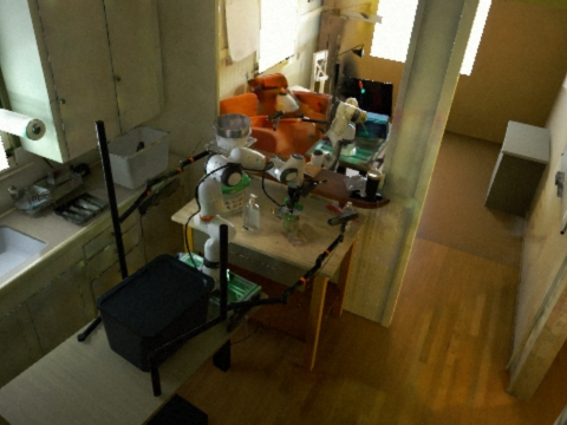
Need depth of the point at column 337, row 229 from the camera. 9.6 ft
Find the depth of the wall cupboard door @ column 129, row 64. 9.7 ft
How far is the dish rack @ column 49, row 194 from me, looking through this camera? 9.5 ft
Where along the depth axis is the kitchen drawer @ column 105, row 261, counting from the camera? 10.0 ft
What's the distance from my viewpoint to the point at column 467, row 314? 12.0 ft
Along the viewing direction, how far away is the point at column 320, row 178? 10.2 ft
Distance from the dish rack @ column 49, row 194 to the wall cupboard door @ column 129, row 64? 3.0 ft
